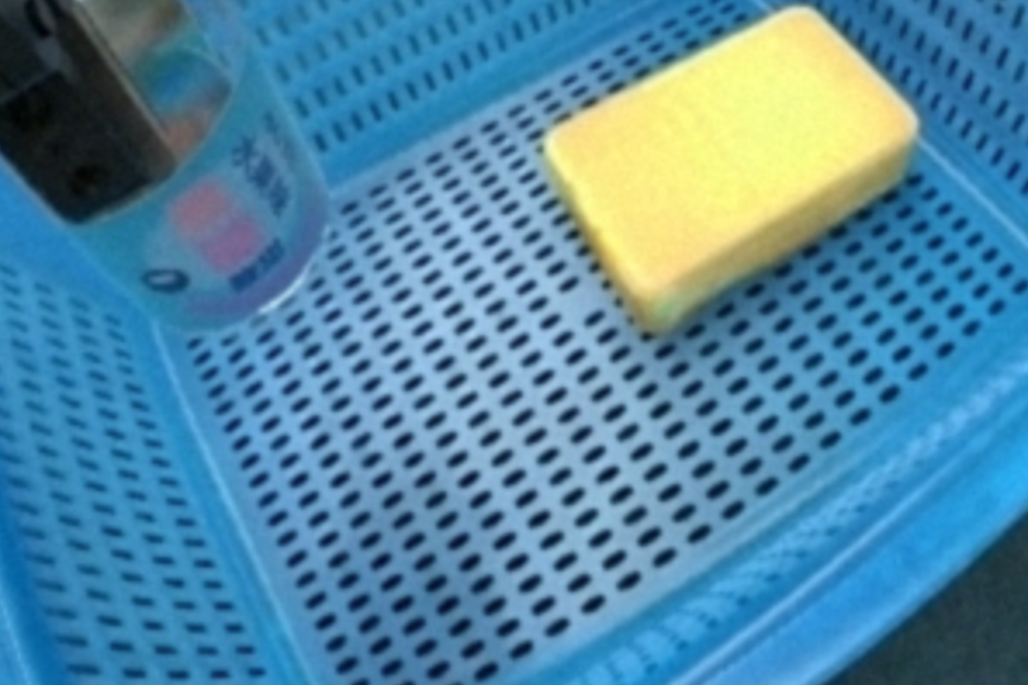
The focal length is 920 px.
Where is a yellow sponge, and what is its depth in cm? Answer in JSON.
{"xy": [822, 136], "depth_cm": 28.1}
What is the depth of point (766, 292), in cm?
28.6
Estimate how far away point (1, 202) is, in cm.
25.8
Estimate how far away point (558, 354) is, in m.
0.284
